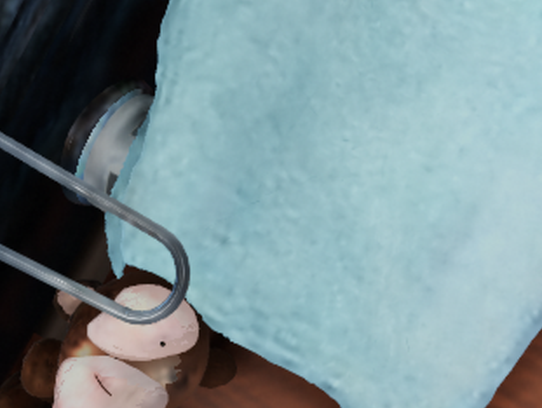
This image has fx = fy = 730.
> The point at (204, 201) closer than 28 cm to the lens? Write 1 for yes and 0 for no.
1
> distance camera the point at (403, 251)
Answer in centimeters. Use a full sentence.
In camera coordinates, the point at (403, 251) has a depth of 16.5 cm.
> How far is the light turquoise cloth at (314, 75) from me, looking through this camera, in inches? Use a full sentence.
The light turquoise cloth at (314, 75) lies at roughly 6.1 in from the camera.
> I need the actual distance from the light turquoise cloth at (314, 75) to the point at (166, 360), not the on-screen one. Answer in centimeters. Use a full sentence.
Measured point to point, the light turquoise cloth at (314, 75) and the point at (166, 360) are 7.0 cm apart.
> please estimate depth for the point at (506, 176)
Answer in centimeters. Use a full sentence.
The estimated depth of the point at (506, 176) from the camera is 16.3 cm.
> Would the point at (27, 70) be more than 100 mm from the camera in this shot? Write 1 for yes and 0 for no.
1
